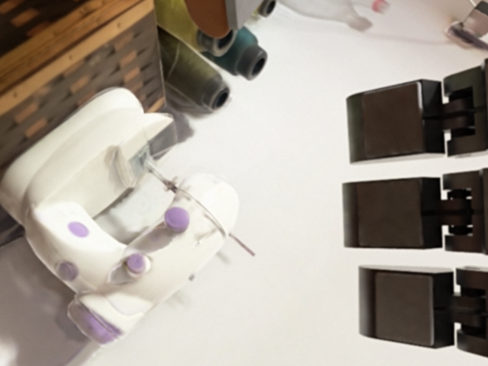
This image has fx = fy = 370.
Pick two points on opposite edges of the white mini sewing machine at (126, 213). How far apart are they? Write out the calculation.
True size: about 20.9 cm
Edge pixels: (67, 119), (175, 291)
Size in the image = sqrt((175 - 67)^2 + (291 - 119)^2) = 203 px
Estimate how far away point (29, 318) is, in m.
0.421
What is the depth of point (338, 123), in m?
0.568
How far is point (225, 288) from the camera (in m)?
0.450
